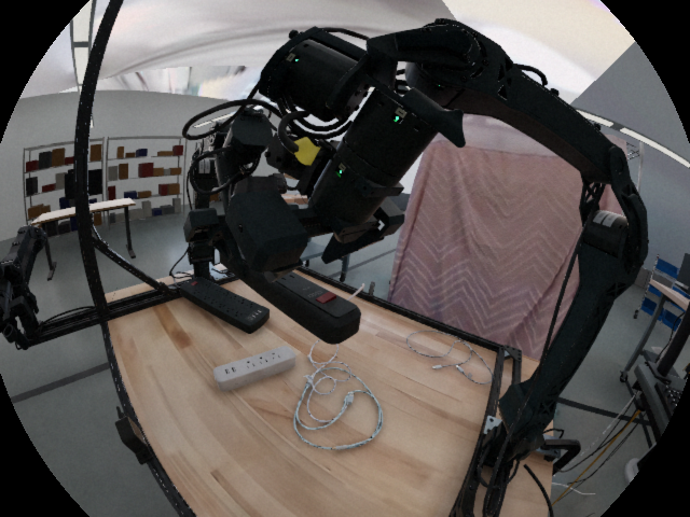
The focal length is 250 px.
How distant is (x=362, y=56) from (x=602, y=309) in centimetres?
33.3

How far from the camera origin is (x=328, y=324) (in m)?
0.233

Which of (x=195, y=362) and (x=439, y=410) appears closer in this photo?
(x=439, y=410)

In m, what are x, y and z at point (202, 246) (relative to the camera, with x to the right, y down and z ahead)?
(-0.424, -0.037, 0.661)

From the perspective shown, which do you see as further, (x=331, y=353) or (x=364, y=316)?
(x=364, y=316)

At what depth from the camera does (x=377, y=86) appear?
0.140 m

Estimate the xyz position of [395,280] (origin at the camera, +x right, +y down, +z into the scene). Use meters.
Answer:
(0.272, 0.120, 1.336)

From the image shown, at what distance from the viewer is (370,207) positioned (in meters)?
0.192

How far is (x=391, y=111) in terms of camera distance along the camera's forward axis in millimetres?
137

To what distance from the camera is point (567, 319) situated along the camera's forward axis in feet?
0.675

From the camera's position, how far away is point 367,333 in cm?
65.0

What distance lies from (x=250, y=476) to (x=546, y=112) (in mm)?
533

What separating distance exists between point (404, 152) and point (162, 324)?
68.6 cm

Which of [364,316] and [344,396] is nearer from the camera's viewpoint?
[344,396]

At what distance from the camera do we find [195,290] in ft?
2.094

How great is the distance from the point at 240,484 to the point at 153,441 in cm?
16.5

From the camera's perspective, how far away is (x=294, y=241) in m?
0.166

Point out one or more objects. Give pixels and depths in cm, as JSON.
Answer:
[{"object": "white power strip", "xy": [279, 357], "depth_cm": 47.8}, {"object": "large black power strip", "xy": [199, 293], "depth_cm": 63.0}]
